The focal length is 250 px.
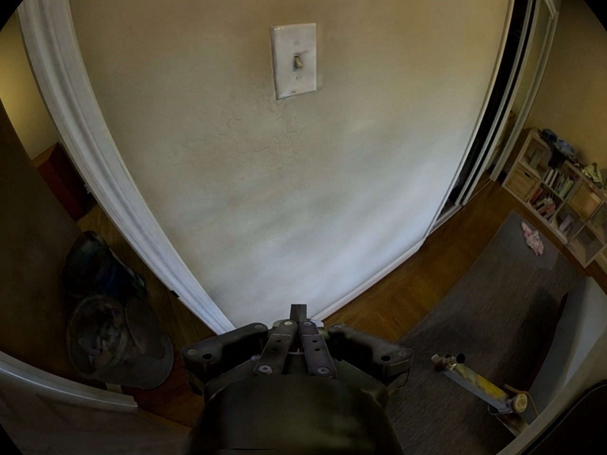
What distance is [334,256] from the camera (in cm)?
89.7

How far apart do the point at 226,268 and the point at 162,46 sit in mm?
495

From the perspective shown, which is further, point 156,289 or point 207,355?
point 156,289

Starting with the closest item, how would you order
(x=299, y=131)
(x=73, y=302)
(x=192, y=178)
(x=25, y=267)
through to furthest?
(x=192, y=178)
(x=299, y=131)
(x=25, y=267)
(x=73, y=302)

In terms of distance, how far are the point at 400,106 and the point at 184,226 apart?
1.886ft

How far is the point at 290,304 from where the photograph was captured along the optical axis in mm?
972

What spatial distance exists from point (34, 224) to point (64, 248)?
33.9cm

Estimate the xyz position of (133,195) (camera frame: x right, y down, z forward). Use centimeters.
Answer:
(-25.7, -4.8, 31.3)

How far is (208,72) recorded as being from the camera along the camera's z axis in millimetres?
278

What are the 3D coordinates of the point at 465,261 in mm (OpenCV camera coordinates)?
(1233, 262, 1608)

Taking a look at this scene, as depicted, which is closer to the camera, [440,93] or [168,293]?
[440,93]

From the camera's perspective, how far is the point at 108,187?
0.930ft

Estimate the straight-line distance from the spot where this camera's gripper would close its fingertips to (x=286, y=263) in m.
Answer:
0.539

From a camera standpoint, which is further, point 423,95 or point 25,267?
point 25,267

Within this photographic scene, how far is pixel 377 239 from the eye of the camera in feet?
3.439

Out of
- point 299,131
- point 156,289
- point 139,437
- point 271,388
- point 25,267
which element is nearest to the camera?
point 271,388

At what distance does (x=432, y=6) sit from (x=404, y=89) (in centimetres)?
24.0

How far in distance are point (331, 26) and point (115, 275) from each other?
161.7 centimetres

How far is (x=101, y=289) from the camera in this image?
1.085 m

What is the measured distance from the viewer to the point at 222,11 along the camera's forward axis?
224mm

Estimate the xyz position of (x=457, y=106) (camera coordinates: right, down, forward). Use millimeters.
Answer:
(565, -445, 717)

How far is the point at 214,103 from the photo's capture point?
12.39 inches

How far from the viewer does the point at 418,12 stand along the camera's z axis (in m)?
0.361

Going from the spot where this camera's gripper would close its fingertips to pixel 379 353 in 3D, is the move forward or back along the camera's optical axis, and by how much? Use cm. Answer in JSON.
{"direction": "back", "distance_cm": 8.5}

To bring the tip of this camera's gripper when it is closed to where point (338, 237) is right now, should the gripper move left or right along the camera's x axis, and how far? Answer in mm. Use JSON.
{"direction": "right", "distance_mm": 121}

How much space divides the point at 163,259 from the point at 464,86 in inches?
40.86

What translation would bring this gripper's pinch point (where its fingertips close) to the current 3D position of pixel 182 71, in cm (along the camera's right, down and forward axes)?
(-15.5, -27.8, 5.6)
